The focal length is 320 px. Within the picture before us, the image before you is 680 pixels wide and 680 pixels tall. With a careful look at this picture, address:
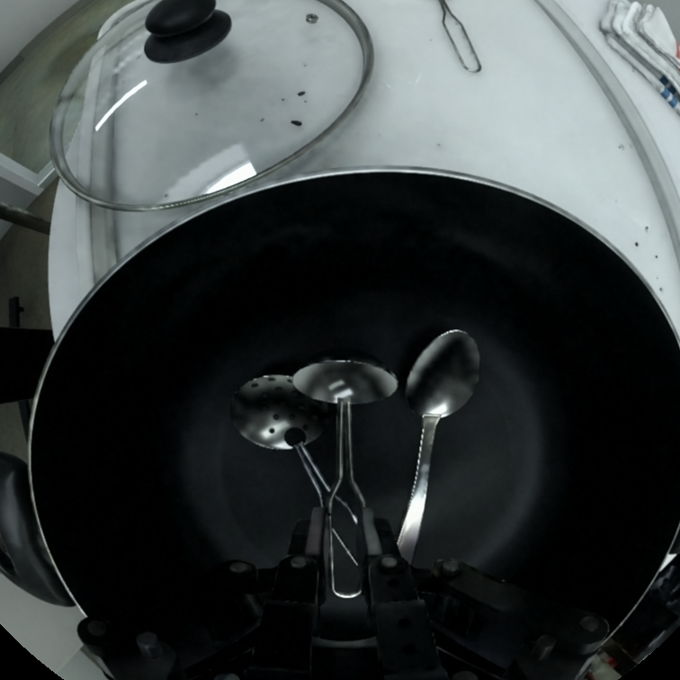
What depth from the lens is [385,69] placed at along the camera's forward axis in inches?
6.41

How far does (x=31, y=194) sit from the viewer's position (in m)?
0.855

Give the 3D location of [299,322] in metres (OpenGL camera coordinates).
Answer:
(-0.020, 0.009, -0.164)

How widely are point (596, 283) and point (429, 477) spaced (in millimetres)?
133

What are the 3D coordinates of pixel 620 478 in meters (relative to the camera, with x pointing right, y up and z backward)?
(0.132, -0.072, -0.106)

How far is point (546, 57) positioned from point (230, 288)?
0.311 meters

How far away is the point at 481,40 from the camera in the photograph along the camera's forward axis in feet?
0.523

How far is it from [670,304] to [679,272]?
3.5cm

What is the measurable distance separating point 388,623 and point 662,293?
0.922 ft

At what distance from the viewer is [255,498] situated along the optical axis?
0.170 m

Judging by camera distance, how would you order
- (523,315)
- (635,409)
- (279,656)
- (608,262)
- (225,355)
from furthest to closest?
(225,355) > (523,315) > (635,409) > (608,262) > (279,656)

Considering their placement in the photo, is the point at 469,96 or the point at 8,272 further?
the point at 8,272

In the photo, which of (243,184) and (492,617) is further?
(243,184)

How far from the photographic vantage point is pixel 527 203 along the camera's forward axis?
0.208 ft

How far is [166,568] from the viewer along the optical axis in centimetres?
13.1

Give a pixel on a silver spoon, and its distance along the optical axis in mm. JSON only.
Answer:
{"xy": [445, 370], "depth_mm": 154}

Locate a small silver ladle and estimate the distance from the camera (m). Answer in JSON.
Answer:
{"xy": [331, 367], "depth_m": 0.126}

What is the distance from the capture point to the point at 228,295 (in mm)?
127

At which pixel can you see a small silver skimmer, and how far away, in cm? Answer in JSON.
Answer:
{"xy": [278, 407], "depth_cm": 16.4}

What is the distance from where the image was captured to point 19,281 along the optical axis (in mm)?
899
